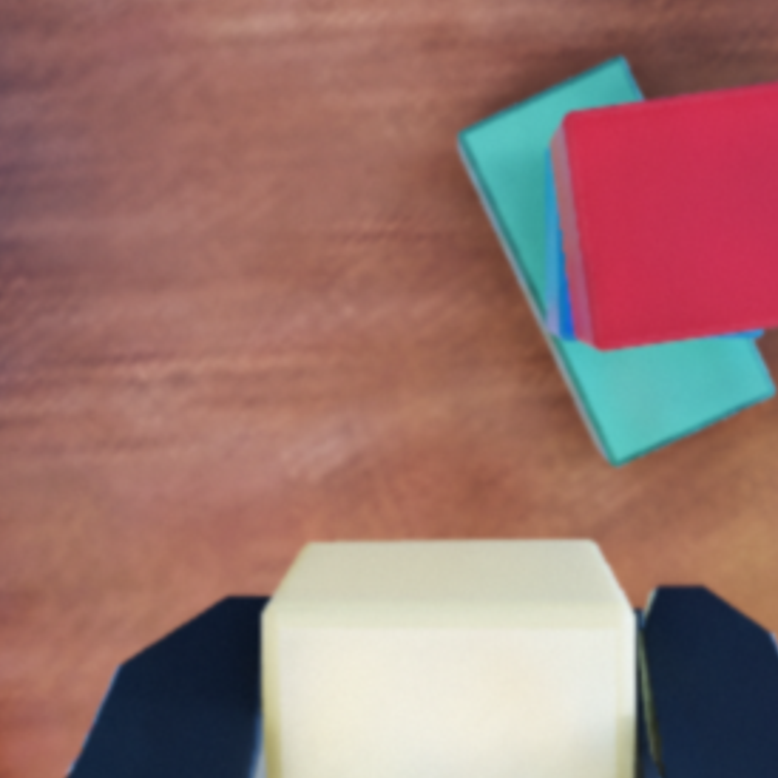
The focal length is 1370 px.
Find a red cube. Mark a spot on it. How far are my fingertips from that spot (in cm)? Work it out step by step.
Where the fingertips would meet: at (450, 661), depth ≈ 12.1 cm
Red cube: at (745, 256), depth ≈ 16.3 cm
Ahead = object depth - fingertip depth = 16.3 - 12.1 = 4.2 cm
Right of the fingertips ≈ 3.5 cm
Down from the fingertips ≈ -3.9 cm
Straight-line distance = sqrt(ahead^2 + right^2 + down^2) = sqrt(4.2^2 + 3.5^2 + (-3.9)^2) = 6.7 cm
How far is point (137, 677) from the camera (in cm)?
10.8
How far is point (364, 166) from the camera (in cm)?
25.1
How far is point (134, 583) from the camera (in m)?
0.26
